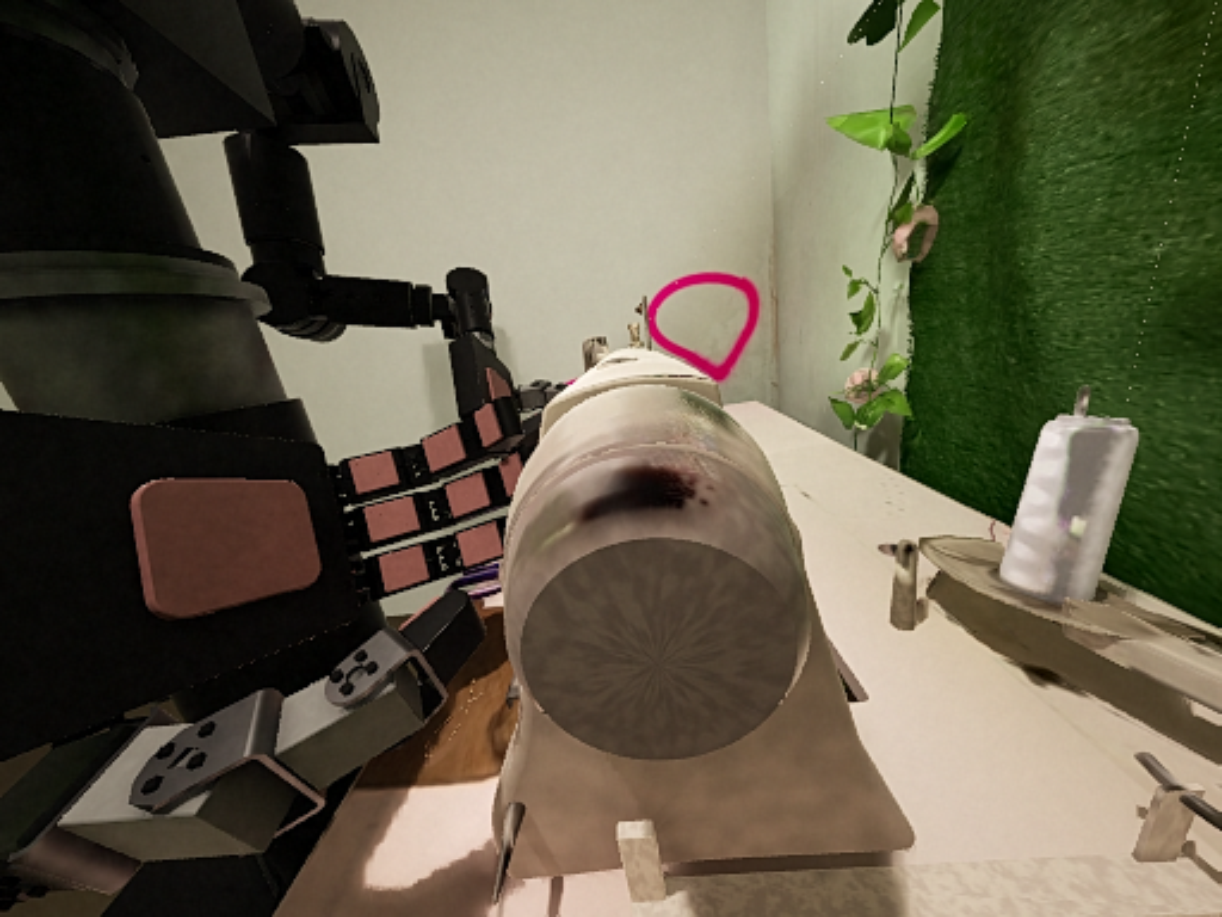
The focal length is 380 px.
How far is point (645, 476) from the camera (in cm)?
8.9
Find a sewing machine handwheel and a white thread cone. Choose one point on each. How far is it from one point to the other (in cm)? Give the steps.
Sewing machine handwheel: at (695, 643), depth: about 8.3 cm
White thread cone: at (1056, 562), depth: about 22.7 cm
Difference in the image plane: about 24.6 cm
Depth difference = 22.7 - 8.3 = 14.4 cm
Straight-line distance = sqrt(difference in the image plane^2 + depth difference^2) = sqrt(24.6^2 + 14.4^2) = 28.5 cm
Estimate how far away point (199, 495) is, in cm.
16.4
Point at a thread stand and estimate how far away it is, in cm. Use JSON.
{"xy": [1156, 638], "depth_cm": 18.7}
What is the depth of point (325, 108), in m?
0.617
